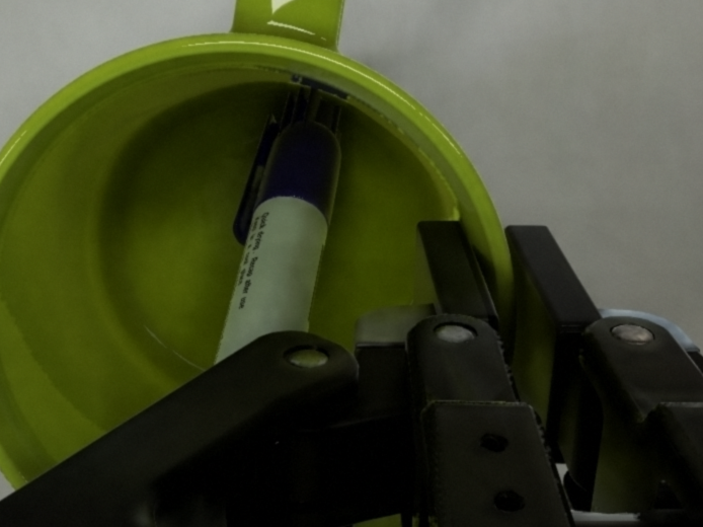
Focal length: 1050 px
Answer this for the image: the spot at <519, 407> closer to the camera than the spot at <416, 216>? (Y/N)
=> Y
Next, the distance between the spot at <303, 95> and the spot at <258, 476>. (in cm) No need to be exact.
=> 12 cm
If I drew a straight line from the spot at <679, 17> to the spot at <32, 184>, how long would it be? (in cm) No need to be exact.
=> 18 cm
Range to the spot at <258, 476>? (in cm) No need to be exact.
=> 13 cm
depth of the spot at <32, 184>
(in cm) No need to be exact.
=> 16 cm
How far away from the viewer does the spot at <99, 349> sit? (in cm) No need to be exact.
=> 22 cm
